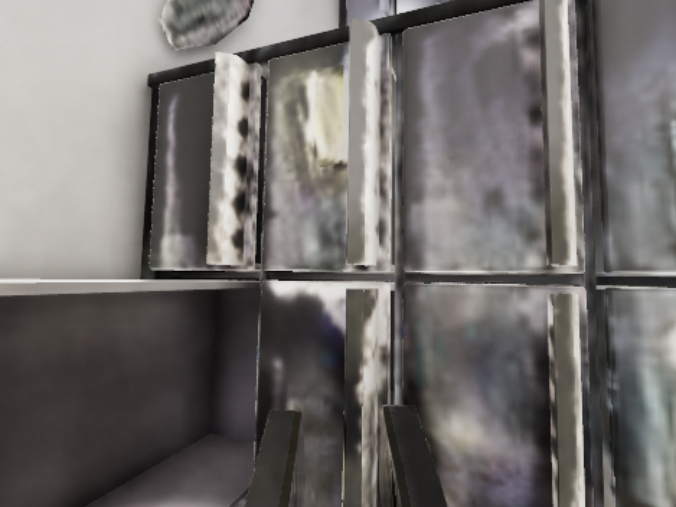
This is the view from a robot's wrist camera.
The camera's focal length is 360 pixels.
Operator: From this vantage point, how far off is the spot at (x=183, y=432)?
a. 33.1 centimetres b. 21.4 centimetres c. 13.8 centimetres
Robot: c
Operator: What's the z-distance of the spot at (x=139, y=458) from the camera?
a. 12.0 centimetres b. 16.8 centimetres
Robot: a
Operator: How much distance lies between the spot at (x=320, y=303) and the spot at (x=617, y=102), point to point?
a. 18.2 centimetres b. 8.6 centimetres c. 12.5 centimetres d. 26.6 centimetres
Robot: b
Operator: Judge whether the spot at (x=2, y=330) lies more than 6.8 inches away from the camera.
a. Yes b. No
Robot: b
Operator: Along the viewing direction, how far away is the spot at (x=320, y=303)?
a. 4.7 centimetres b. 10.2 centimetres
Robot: b
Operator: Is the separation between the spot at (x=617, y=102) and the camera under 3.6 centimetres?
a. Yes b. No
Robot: b
